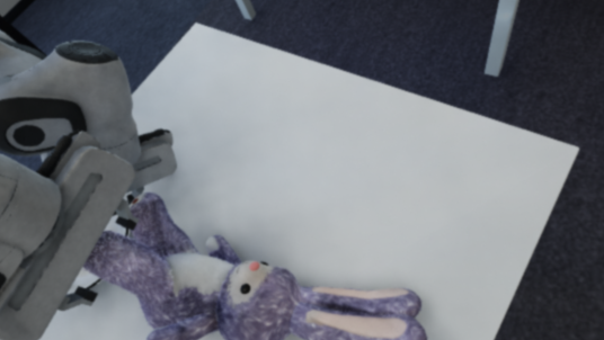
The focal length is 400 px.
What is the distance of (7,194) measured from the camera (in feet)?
1.042

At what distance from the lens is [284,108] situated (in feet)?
2.385

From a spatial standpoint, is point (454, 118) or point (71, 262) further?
point (454, 118)

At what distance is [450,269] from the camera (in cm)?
52.6

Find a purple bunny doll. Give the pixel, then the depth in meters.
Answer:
[177, 287], 0.500 meters

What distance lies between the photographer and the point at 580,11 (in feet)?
5.010

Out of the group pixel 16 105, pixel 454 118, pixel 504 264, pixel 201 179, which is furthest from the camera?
pixel 201 179

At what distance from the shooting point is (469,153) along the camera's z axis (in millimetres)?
592

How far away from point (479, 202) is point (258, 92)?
43.6cm

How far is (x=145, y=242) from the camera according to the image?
536 mm

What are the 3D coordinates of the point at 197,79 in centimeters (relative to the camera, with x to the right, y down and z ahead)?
(-22.0, -19.1, 82.7)

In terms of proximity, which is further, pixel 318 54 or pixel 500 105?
pixel 318 54

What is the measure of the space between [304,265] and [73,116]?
36.7 cm

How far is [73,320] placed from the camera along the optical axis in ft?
2.108

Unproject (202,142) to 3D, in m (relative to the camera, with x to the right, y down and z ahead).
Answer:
(-0.188, -0.052, 0.743)

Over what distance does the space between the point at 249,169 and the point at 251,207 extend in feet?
0.239

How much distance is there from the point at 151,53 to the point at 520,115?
1.805 meters

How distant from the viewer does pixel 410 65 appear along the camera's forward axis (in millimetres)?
1627
